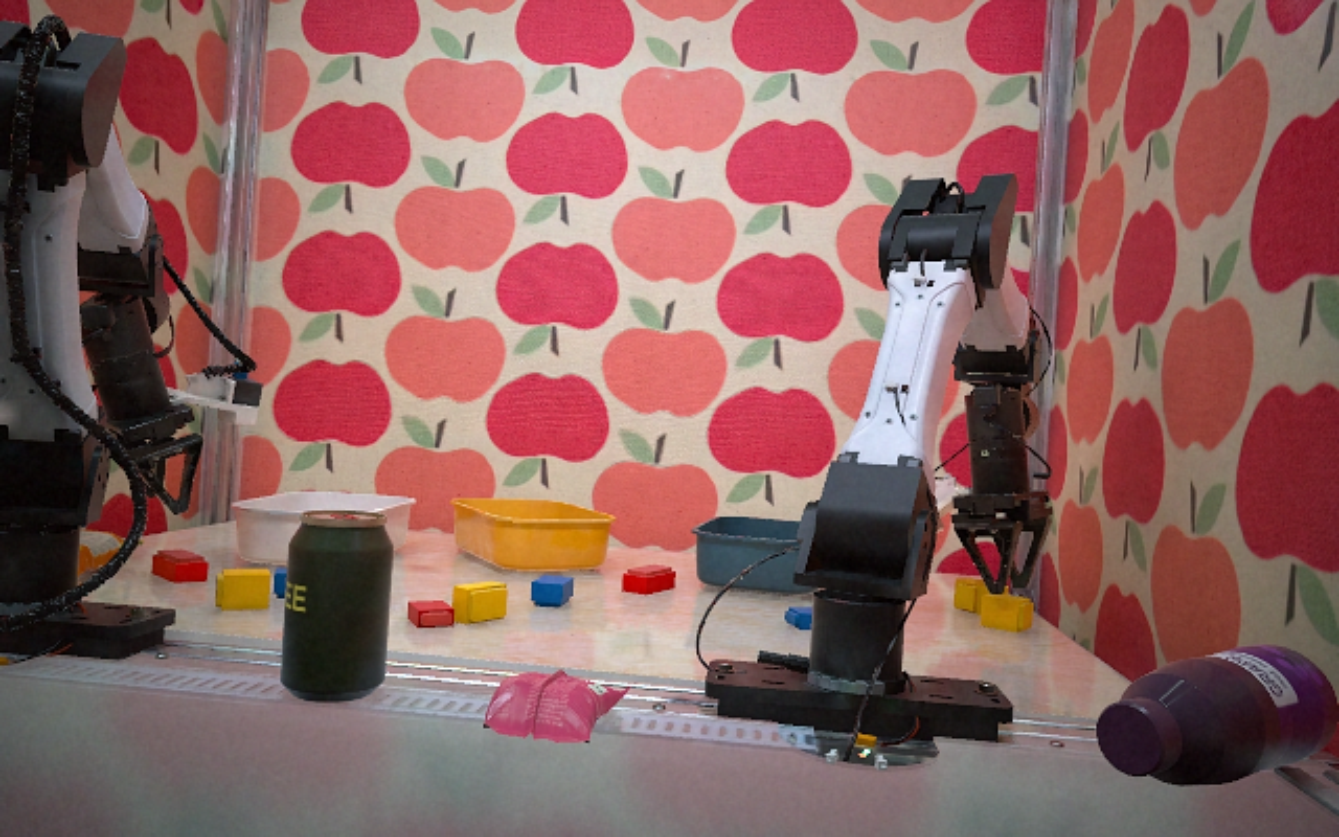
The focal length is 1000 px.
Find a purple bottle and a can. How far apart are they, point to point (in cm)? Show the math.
Purple bottle: at (1279, 722), depth ~ 56.4 cm
Can: at (333, 645), depth ~ 62.0 cm
Difference across the image ~ 55.4 cm
Depth difference = 62.0 - 56.4 = 5.6 cm
Total distance = sqrt(difference across the image**2 + depth difference**2) = sqrt(55.4**2 + 5.6**2) = 55.7 cm
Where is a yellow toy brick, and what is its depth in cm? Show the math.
Location: (1013, 612)
Edge pixels: (981, 611), (1033, 615)
Apparent size = sqrt((1033 - 981)**2 + (615 - 611)**2) = 52 px
Actual size ~ 5.0 cm
Distance = focal length * actual size / apparent size = 1000 * 5.0 / 52 = 96.2 cm
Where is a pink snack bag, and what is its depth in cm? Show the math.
Location: (570, 706)
Edge pixels: (492, 695), (604, 714)
Apparent size = sqrt((604 - 492)**2 + (714 - 695)**2) = 114 px
Actual size ~ 7.0 cm
Distance = focal length * actual size / apparent size = 1000 * 7.0 / 114 = 61.4 cm
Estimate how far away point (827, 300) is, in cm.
148.5
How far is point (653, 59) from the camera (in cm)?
152.8
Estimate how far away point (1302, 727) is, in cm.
58.0
